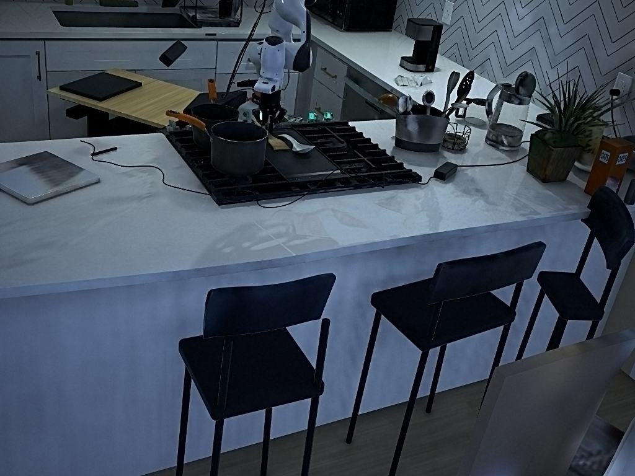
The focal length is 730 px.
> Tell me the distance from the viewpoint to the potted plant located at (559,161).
Approximately 2.72 metres.
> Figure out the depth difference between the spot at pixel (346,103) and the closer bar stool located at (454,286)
Approximately 1.93 metres.
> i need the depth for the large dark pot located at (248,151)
Approximately 2.35 metres.
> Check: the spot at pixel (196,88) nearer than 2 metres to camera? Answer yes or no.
No.
